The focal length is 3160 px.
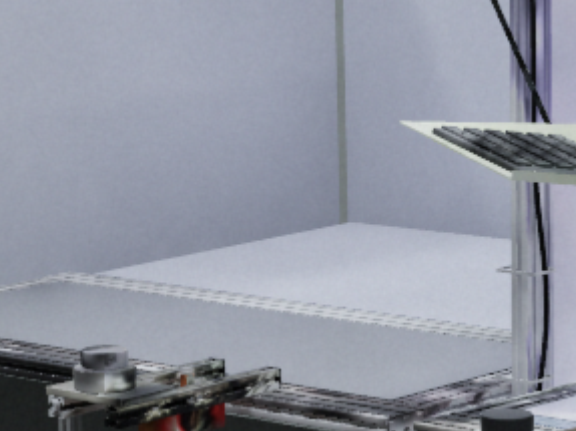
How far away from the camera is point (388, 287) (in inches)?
210.88

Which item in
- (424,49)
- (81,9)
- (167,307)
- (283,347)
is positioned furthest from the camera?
(424,49)

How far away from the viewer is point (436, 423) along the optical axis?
4.294 metres

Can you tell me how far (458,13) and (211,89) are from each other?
48.0 centimetres

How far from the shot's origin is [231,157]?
5886 mm

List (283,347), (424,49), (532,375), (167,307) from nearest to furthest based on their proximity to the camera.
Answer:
(532,375), (283,347), (167,307), (424,49)

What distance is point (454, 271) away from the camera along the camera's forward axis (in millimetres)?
5499

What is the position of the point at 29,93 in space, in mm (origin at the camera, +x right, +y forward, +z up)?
(-450, 5482, 213)

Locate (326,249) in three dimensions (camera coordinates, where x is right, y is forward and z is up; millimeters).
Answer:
(70, 5766, -62)

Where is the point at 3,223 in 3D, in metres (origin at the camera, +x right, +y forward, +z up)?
(-0.493, 5.461, -0.014)

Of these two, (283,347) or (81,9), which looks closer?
(283,347)

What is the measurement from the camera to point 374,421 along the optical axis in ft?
14.283

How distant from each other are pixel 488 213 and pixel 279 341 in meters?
1.085

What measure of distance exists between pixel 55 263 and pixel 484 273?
2.480 ft

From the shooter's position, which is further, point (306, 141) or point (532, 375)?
point (306, 141)

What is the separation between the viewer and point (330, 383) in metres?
4.567

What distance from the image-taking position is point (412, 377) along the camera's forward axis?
4.596 meters

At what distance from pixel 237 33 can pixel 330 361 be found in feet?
4.207

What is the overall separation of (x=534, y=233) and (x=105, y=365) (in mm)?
648

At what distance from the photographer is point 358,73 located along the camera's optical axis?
6.055m

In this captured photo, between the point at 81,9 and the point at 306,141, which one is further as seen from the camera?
the point at 306,141

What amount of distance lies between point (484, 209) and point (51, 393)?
1.671 metres

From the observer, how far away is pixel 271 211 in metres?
5.983
